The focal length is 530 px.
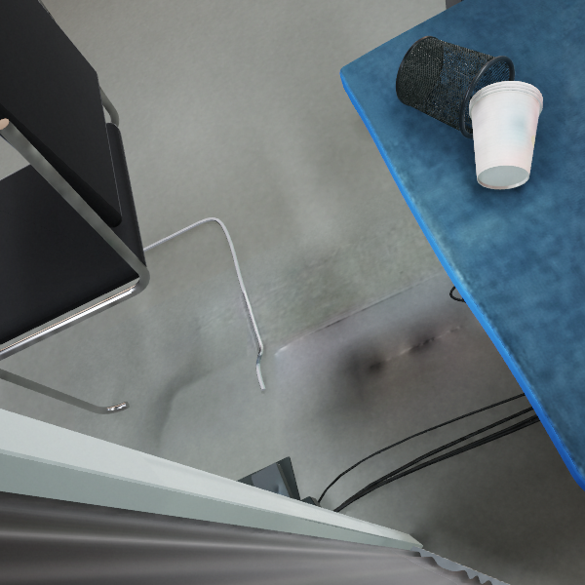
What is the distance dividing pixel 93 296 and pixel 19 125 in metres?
0.41

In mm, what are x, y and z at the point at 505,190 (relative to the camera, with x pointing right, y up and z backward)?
(229, 110, -565)

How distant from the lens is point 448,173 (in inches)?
23.54

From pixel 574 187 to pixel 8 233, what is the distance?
1.13 metres

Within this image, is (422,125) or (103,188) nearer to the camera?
(422,125)

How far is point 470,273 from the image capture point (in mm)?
537

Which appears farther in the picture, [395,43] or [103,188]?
[103,188]

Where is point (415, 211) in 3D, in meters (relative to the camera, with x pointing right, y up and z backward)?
(0.140, 0.092, -0.596)

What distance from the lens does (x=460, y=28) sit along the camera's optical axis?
27.09 inches

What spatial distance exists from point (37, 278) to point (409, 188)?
82.7cm

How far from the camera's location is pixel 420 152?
0.62m

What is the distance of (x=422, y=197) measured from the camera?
0.59 metres

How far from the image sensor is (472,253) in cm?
54.6

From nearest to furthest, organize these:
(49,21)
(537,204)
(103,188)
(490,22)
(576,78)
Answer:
(537,204) < (576,78) < (490,22) < (103,188) < (49,21)

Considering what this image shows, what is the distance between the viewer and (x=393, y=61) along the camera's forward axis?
0.70 meters

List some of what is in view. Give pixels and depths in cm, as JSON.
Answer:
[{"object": "black mesh pen holder", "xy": [409, 72], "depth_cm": 59.2}, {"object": "white paper cup", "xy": [500, 122], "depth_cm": 53.0}]

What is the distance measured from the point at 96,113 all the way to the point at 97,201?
260mm

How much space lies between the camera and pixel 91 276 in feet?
3.43
